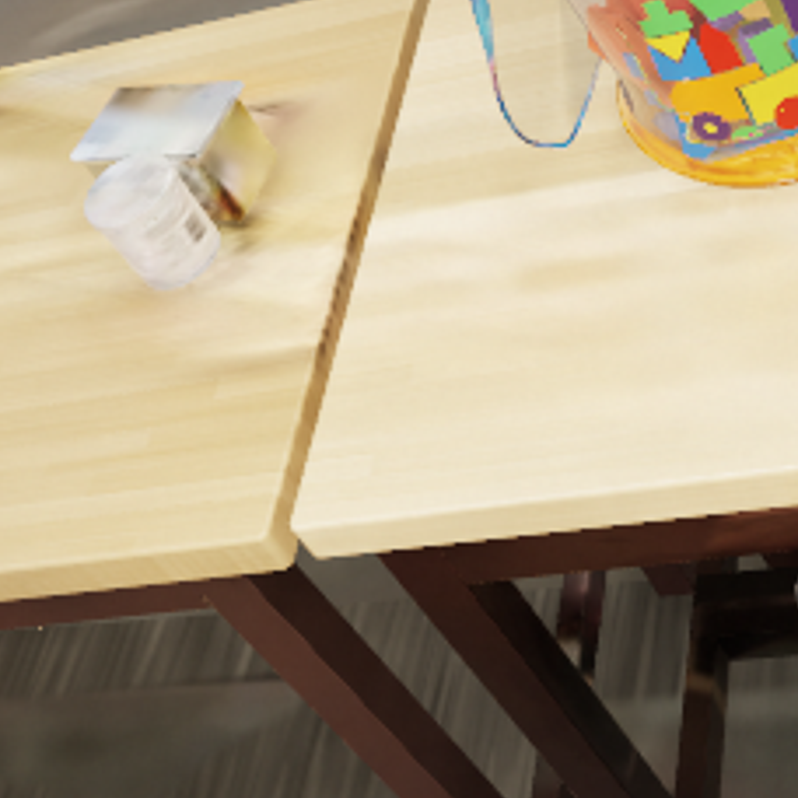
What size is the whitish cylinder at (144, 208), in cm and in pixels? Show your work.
Real span ≈ 10.9 cm
Edge pixels: (108, 170), (202, 270)
Span in the image = sqrt((202 - 108)^2 + (270 - 170)^2) = 137 px
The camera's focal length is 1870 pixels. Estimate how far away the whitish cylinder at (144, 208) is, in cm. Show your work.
Distance = focal length * real span / span in the image = 1870 * 10.9 / 137 = 148.8 cm
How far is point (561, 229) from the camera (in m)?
1.398
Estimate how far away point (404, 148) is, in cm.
153.0
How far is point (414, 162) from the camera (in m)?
1.513
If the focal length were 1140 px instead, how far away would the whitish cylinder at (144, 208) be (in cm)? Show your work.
Distance = focal length * real span / span in the image = 1140 * 10.9 / 137 = 90.7 cm
